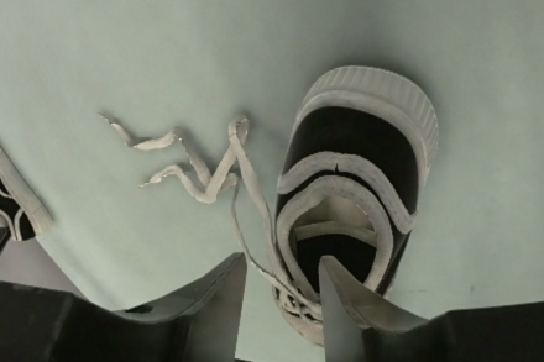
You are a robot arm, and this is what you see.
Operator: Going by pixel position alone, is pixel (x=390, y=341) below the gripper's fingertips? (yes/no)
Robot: yes
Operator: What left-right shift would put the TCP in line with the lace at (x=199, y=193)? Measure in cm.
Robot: left: 6.8 centimetres
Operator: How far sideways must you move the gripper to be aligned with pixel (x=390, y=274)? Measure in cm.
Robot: right: 5.8 centimetres
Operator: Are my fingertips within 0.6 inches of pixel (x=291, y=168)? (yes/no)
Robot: no
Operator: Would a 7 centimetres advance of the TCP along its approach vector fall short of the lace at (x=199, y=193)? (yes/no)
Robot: yes
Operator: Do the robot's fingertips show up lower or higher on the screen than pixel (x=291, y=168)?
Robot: lower
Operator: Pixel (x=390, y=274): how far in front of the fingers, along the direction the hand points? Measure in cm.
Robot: ~0.9 centimetres
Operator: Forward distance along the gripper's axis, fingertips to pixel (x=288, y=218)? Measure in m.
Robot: ~0.019 metres
